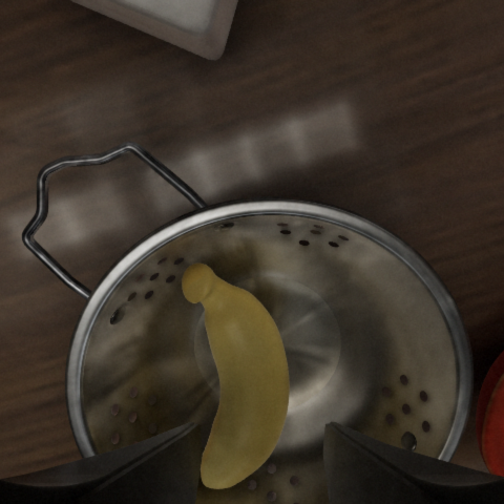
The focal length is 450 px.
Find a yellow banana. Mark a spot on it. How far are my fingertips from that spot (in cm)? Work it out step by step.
Where the fingertips would meet: at (262, 436), depth ≈ 11.8 cm
Yellow banana: at (256, 380), depth ≈ 12.1 cm
Forward = object depth - fingertip depth = 12.1 - 11.8 = 0.3 cm
Right of the fingertips ≈ -0.2 cm
Down from the fingertips ≈ -1.4 cm
Straight-line distance = √(forward² + right² + down²) = √(0.3² + (-0.2)² + (-1.4)²) = 1.4 cm
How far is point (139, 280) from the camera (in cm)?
11.1
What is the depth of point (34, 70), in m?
0.124
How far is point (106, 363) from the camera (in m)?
0.117
